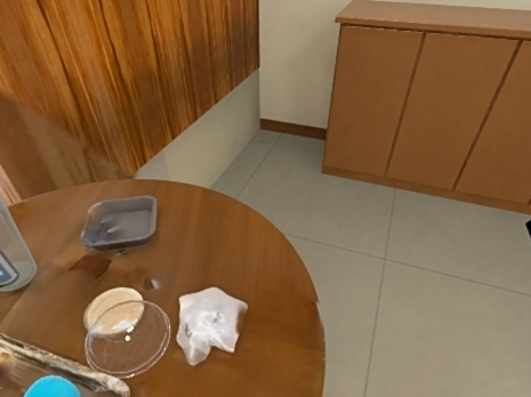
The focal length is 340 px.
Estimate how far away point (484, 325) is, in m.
1.261
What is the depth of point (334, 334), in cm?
123.3
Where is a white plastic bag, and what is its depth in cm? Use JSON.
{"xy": [212, 308], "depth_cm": 41.0}
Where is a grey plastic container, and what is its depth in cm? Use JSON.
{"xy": [102, 224], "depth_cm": 54.0}
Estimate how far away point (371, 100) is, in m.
1.627
